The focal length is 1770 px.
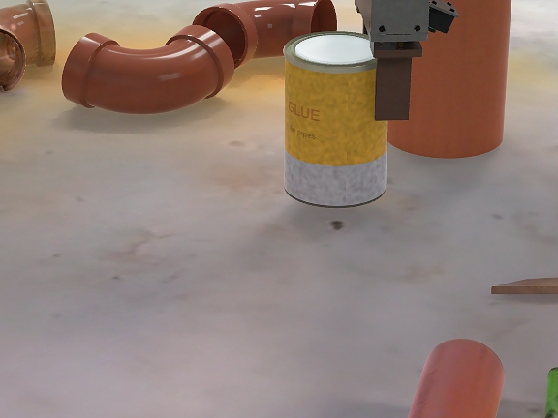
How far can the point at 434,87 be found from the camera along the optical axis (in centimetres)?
154.7

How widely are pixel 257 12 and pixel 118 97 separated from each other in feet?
0.672

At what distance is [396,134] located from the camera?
62.59 inches

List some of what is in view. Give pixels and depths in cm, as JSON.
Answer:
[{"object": "yellow glue tin", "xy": [339, 129], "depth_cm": 139.5}, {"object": "orange pipe elbow", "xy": [181, 78], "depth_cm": 163.5}]

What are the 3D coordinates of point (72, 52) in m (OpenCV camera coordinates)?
(-0.191, -0.145, 1.635)

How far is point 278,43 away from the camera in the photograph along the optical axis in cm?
176.9

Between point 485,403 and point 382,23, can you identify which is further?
point 382,23

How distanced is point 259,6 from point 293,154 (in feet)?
1.244

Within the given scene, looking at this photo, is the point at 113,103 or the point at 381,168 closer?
the point at 381,168

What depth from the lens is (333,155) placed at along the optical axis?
4.609 ft

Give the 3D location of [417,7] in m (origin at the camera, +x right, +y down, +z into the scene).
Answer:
(0.103, -0.151, 1.327)

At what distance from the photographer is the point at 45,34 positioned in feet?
5.725

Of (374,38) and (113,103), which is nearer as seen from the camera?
(374,38)

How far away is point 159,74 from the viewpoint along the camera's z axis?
5.340 ft

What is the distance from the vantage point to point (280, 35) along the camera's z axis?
69.49 inches

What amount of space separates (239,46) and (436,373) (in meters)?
0.743

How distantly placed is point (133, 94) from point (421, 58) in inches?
10.77

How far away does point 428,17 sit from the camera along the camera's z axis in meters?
1.331
